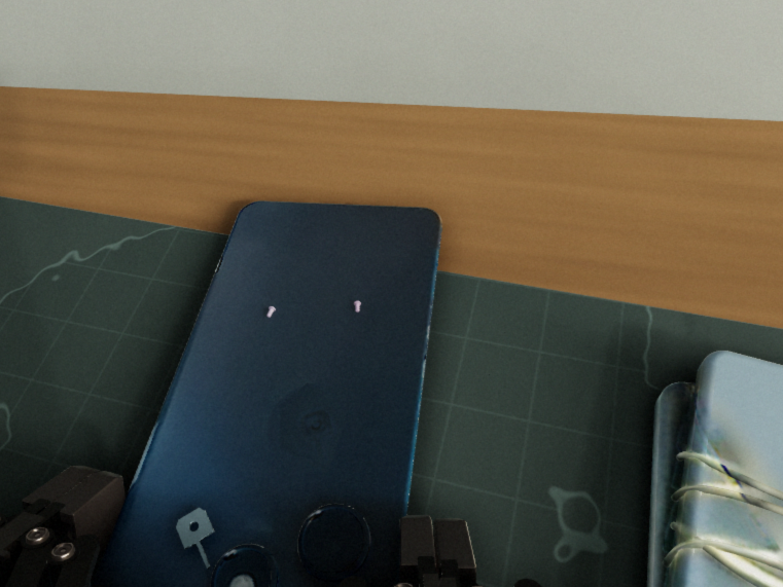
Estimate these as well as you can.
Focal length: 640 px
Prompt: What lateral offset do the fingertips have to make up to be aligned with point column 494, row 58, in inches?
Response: It's 1.8 in to the right.

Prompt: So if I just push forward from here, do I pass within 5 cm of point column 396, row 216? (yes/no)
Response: no

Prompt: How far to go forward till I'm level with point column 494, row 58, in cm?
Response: 21.4 cm or so.

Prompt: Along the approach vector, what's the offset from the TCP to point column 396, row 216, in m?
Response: 0.088 m from the fingertips.

